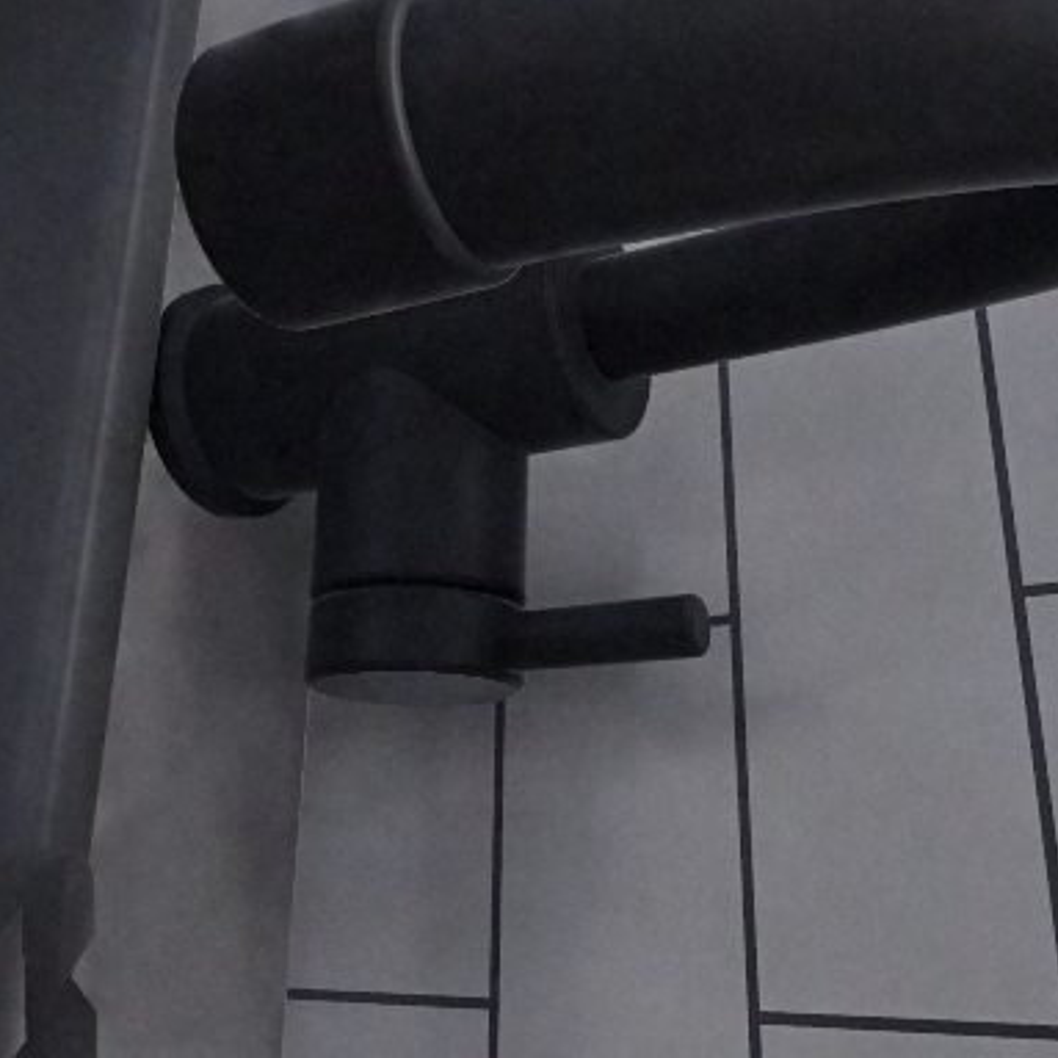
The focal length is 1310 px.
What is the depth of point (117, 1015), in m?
0.167
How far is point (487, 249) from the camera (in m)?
0.074
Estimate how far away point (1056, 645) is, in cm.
15.9
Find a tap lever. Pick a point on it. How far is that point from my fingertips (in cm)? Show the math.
Where the fingertips would meet: at (639, 962), depth ≈ 7.5 cm
Tap lever: at (360, 653), depth ≈ 15.9 cm
Forward = object depth − fingertip depth = 15.9 − 7.5 = 8.4 cm
Right of the fingertips ≈ -2.5 cm
Down from the fingertips ≈ -0.1 cm
Straight-line distance = √(forward² + right² + down²) = √(8.4² + (-2.5)² + (-0.1)²) = 8.8 cm
